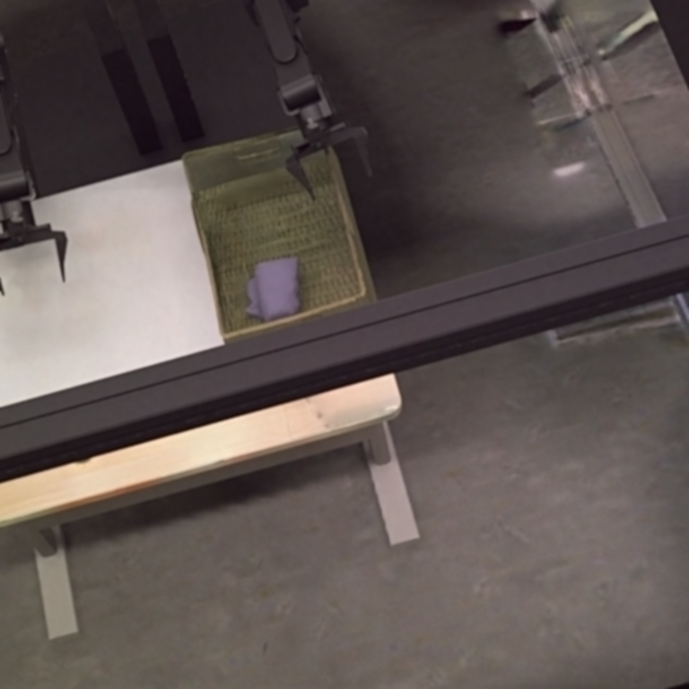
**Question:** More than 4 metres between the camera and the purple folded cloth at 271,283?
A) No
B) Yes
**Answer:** A) No

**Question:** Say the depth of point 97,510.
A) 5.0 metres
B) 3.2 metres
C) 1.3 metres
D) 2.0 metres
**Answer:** B) 3.2 metres

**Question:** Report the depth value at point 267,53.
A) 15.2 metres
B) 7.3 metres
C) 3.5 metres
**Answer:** C) 3.5 metres

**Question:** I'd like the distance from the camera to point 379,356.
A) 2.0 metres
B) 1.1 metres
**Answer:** B) 1.1 metres

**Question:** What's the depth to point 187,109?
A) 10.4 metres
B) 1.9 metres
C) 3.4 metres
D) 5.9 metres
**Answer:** C) 3.4 metres

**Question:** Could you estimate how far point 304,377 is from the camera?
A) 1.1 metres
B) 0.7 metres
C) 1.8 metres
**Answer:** A) 1.1 metres

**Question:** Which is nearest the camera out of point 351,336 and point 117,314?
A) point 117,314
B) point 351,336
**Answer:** B) point 351,336

